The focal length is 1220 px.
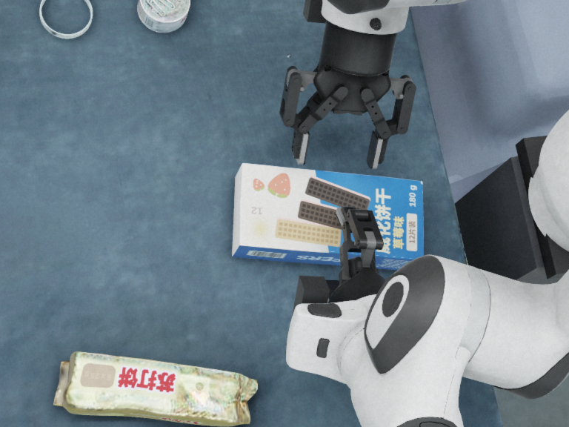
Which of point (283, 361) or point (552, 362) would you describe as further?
point (283, 361)

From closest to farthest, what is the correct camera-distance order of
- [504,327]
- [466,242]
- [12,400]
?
[504,327] → [12,400] → [466,242]

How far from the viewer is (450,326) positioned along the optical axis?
3.363 ft

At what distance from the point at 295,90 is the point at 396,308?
32.3 centimetres

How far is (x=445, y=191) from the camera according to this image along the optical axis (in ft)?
4.789

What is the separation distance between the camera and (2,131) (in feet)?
4.457

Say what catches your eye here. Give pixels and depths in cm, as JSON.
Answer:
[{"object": "snack package", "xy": [83, 394], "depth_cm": 125.0}]

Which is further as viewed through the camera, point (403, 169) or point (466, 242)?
point (466, 242)

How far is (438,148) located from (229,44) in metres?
0.280

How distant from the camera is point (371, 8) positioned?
3.619 ft

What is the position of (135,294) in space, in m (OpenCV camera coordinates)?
(-0.164, 0.089, 1.340)

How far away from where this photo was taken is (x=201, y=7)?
4.779ft

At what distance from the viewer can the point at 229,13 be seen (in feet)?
4.799

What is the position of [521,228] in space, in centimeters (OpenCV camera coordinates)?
(28.8, 1.8, 148.7)

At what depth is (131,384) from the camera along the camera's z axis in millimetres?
1260

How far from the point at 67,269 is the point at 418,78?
1.605 feet

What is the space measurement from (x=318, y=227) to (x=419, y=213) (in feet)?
0.398

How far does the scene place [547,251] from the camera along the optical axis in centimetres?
145.2
